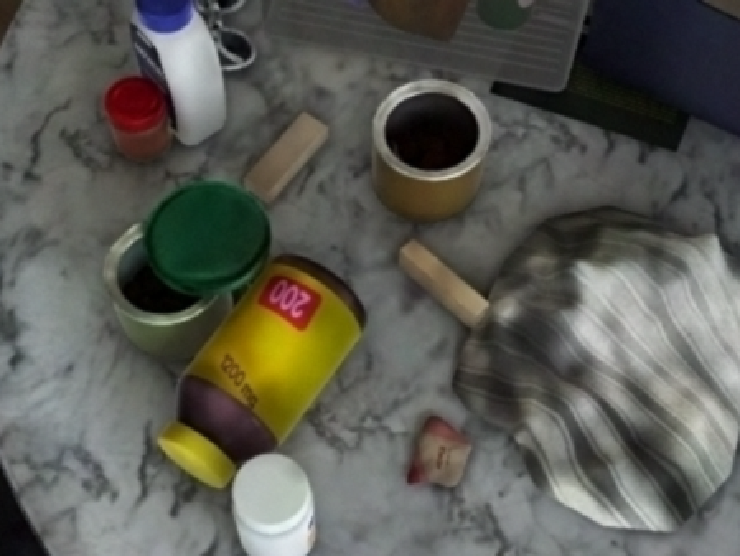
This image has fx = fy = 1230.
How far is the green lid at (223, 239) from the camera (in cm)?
85.5
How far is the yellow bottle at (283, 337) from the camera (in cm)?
83.0
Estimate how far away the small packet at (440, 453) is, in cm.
87.6
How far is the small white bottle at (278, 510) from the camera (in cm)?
76.5
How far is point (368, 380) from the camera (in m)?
0.882
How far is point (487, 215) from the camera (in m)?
0.931
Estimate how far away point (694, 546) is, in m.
0.828
